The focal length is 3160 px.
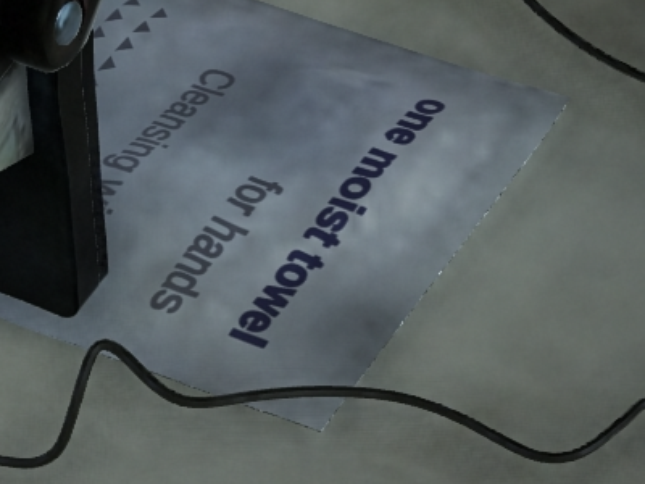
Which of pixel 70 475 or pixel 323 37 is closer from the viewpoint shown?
pixel 70 475

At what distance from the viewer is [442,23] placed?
40.6cm

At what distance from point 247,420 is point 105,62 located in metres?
0.06

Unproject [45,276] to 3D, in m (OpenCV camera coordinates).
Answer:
(-0.030, 0.004, 0.344)

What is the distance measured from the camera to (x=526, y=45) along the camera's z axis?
40.2 cm

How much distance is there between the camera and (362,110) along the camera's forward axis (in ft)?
1.27

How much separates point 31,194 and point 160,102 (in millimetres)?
56

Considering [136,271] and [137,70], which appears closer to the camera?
[136,271]

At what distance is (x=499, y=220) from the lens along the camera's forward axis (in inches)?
14.85

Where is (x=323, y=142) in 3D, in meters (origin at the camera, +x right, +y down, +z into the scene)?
(0.000, -0.012, 0.383)

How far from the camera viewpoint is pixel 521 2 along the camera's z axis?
0.41 m

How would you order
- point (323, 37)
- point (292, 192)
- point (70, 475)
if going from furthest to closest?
point (323, 37), point (292, 192), point (70, 475)

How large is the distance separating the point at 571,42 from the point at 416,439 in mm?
64

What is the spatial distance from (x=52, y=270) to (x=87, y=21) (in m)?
0.04

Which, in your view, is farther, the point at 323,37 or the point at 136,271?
the point at 323,37

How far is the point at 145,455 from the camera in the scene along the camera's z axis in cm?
34.8

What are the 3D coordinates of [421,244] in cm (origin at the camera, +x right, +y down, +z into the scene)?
(1.2, 0.0, 37.2)

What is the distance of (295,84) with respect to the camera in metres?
0.39

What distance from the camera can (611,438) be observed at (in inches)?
13.35

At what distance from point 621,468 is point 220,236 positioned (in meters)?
0.06

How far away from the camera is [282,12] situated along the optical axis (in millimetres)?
405

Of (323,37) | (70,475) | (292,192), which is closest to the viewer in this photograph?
(70,475)

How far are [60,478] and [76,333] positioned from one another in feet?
0.07
